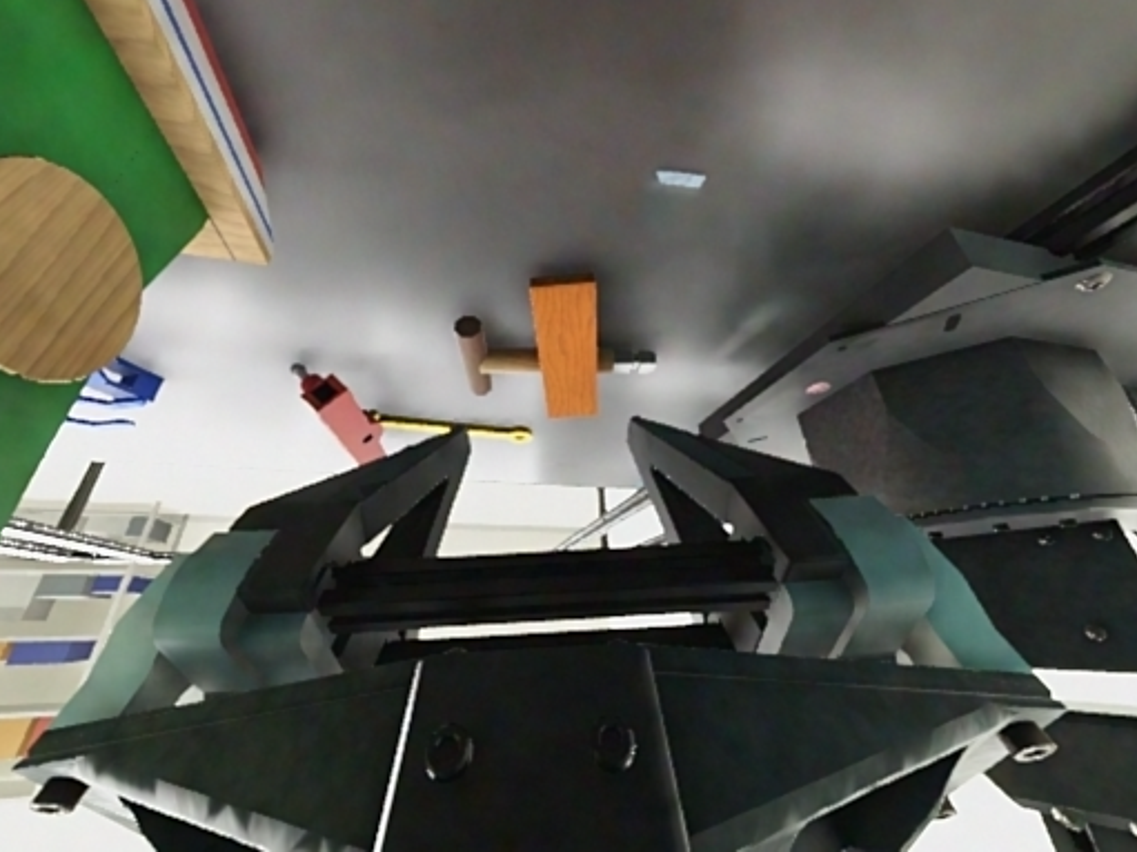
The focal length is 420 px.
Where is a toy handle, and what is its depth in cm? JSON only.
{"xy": [512, 359], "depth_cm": 24.5}
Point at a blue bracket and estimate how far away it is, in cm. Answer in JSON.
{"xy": [141, 377], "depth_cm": 26.6}
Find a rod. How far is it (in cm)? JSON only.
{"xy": [432, 426], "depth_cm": 33.8}
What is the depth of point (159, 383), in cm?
27.5
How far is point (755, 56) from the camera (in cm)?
12.4
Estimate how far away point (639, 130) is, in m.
0.142
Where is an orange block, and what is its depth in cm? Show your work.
Pixel: (570, 368)
Edges: (538, 347), (595, 343)
Apparent size = sqrt((595 - 538)^2 + (347 - 343)^2) = 57 px
Real size: about 2.9 cm
Depth = focal length * real size / apparent size = 420 * 2.9 / 57 = 21.4 cm
